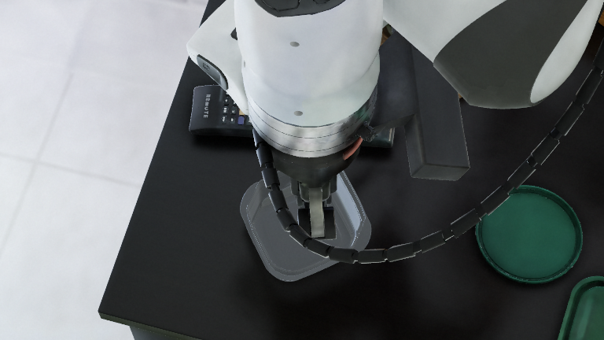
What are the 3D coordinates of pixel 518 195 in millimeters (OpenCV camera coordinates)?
(180, 21, 1082)

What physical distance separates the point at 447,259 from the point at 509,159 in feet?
0.35

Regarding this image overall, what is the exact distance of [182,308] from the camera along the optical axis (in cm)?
104.5

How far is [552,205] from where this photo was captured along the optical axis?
1.08 m

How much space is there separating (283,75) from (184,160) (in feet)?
1.17

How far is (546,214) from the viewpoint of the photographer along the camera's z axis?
1.07m

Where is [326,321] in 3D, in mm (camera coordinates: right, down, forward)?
(20, 121, 1039)

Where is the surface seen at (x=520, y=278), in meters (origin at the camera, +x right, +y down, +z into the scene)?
(0.177, 0.087, 1.052)

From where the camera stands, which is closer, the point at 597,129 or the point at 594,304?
the point at 594,304

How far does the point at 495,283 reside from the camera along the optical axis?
105.2cm

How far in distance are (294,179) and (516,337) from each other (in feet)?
0.81

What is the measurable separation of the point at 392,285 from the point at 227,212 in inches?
5.91

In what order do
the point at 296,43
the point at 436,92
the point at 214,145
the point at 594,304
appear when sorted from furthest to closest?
the point at 214,145, the point at 594,304, the point at 436,92, the point at 296,43

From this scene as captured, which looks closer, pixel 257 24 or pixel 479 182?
pixel 257 24

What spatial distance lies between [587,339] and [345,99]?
0.35m

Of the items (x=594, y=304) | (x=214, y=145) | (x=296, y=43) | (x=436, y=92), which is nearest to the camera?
(x=296, y=43)

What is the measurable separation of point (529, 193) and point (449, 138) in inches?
9.51

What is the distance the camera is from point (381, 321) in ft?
3.41

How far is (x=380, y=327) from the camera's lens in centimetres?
103.7

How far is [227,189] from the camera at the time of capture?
1.09 metres

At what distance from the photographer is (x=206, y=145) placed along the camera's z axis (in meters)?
1.11

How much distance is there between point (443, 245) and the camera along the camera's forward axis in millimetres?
1066

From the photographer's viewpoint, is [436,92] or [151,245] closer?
[436,92]
